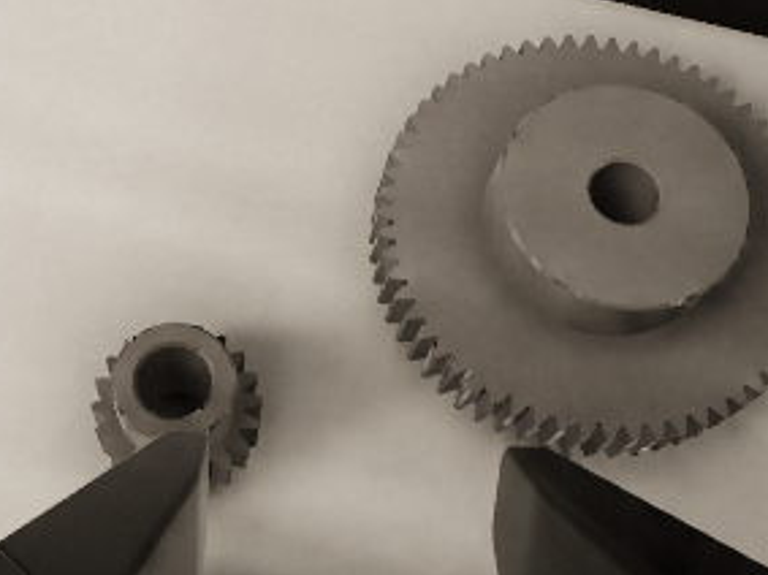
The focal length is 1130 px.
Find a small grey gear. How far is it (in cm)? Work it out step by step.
Pixel: (145, 375)
Edge pixels: (95, 385), (260, 413)
Apparent size = √((260 − 95)² + (413 − 385)²) = 167 px
Real size ≈ 2.3 cm
Depth = focal length × real size / apparent size = 1130 × 2.3 / 167 = 15.6 cm
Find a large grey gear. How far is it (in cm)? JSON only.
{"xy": [522, 183], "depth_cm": 14.9}
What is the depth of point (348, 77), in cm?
17.8
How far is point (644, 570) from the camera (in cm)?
7.7
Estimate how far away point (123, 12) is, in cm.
18.1
